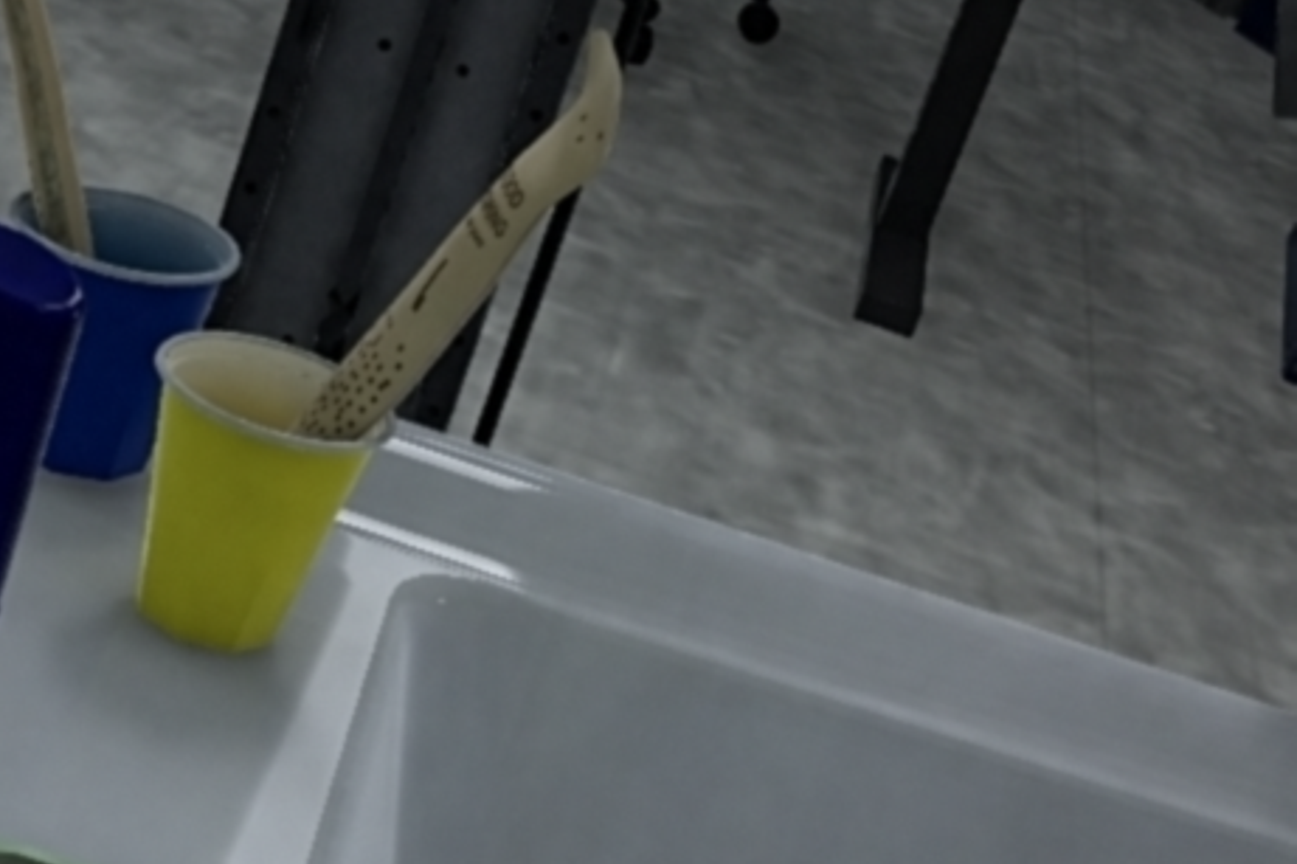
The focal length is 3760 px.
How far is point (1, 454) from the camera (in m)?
0.84
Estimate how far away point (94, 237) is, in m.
1.24
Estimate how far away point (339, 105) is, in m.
1.85
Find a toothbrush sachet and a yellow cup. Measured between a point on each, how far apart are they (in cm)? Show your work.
Toothbrush sachet: pixel (445, 285), depth ≈ 110.1 cm
Yellow cup: pixel (223, 401), depth ≈ 115.8 cm
Difference across the image ≈ 7.2 cm
Depth difference = 115.8 - 110.1 = 5.7 cm
Straight-line distance = √(difference across the image² + depth difference²) = √(7.2² + 5.7²) = 9.2 cm
